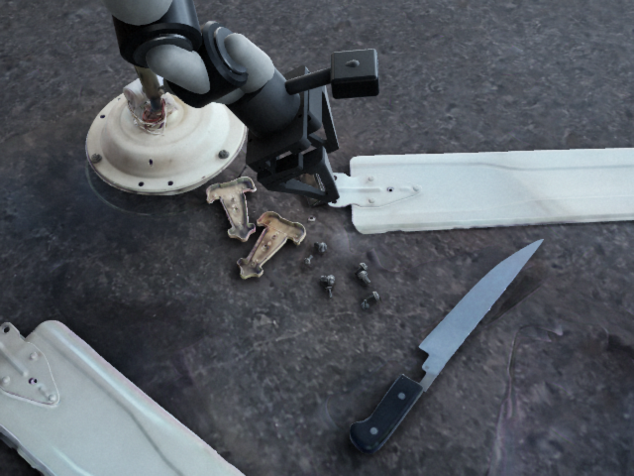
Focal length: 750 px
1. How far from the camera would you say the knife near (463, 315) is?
I'd estimate 779 mm.
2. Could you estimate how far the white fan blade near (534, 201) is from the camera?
About 865 mm from the camera.
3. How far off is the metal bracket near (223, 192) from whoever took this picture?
Close to 901 mm.
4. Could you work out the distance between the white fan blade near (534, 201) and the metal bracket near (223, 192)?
My estimate is 363 mm.
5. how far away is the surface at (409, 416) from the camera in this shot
That's 721 mm.
